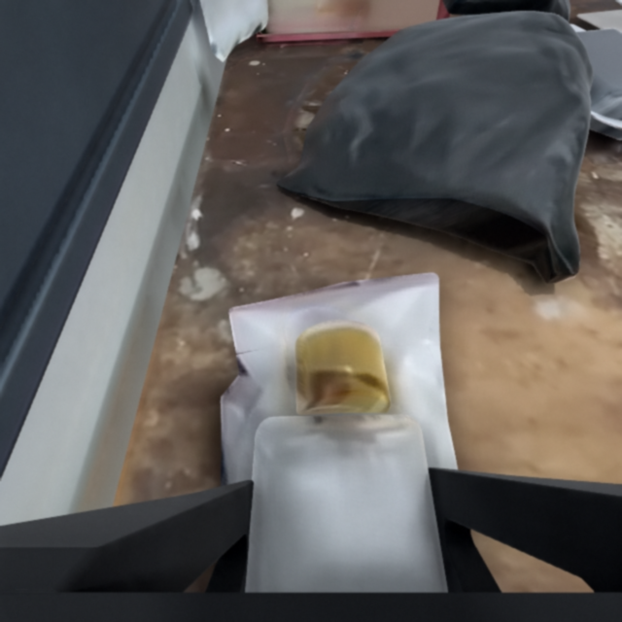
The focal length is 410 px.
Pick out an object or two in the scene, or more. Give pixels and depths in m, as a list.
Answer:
- black pouch (459,113): 0.152 m

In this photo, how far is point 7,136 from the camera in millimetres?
96

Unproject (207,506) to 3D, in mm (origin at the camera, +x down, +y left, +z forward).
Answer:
(29, 16, 61)

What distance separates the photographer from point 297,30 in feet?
0.90

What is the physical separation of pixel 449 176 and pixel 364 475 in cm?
11.1

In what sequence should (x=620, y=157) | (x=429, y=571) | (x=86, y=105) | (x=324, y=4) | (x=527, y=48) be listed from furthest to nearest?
(x=324, y=4)
(x=620, y=157)
(x=527, y=48)
(x=86, y=105)
(x=429, y=571)

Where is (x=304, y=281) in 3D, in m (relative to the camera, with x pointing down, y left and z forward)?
(-0.012, 0.003, 0.165)

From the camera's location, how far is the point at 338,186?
17.7 cm

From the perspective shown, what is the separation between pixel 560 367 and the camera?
0.14 metres

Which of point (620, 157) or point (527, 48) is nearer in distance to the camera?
point (527, 48)

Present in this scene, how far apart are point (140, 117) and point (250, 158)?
0.06 metres

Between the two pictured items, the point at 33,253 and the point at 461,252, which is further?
the point at 461,252

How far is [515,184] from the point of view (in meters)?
0.14

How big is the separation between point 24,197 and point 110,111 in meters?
0.06

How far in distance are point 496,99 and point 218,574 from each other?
0.17 m

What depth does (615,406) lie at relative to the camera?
131mm

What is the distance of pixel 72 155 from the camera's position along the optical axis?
121 millimetres

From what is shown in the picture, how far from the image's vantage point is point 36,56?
0.350 feet
